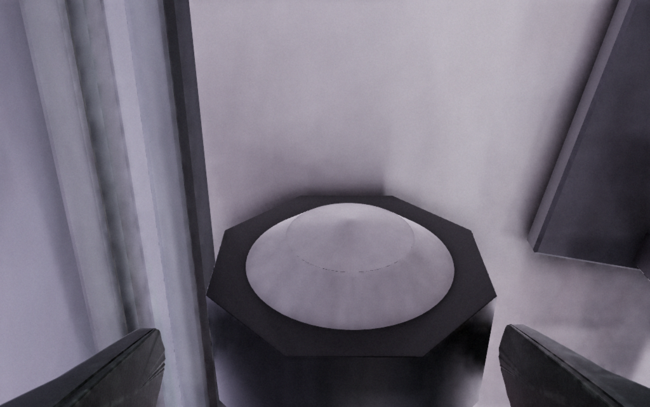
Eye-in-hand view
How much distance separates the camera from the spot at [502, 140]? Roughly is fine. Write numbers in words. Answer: Six inches.
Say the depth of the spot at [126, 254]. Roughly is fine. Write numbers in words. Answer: Nine inches.
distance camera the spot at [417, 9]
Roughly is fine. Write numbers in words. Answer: Six inches.
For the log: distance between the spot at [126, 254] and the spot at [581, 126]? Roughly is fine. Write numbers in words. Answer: Seven inches.
